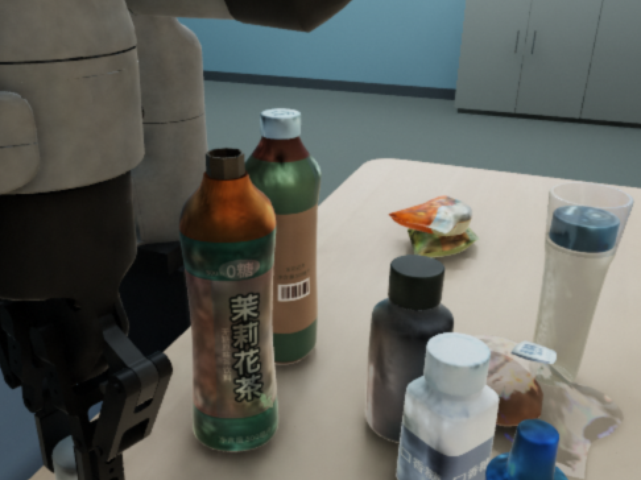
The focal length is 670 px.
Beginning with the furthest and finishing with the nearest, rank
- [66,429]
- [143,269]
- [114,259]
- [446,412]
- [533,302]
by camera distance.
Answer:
[143,269]
[533,302]
[446,412]
[66,429]
[114,259]

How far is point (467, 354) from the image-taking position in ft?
1.344

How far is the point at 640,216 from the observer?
0.933m

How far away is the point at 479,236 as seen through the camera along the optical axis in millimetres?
858

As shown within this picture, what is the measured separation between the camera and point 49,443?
1.108ft

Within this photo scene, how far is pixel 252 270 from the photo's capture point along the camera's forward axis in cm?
42.1

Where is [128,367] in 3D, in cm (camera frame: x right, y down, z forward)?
(-7.9, 5.2, 26.9)

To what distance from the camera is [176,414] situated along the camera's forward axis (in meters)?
0.517

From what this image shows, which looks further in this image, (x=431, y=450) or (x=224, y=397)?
(x=224, y=397)

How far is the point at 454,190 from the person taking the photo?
40.04 inches

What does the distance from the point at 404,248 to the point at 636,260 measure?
0.883ft

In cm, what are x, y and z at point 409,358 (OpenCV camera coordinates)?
(6.1, 8.2, 46.1)

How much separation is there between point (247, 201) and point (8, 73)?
0.675 feet

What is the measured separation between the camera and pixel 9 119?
0.221 m

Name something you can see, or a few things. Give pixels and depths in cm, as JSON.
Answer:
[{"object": "white bottle", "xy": [435, 433], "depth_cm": 41.3}, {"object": "orange snack packet", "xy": [451, 212], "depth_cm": 78.2}, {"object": "tea bottle", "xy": [243, 270], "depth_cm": 41.8}, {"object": "clear container", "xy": [558, 302], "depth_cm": 53.4}]

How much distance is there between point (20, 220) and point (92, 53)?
0.223ft

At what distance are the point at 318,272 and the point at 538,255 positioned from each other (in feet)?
0.882

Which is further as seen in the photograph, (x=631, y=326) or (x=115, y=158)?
(x=631, y=326)
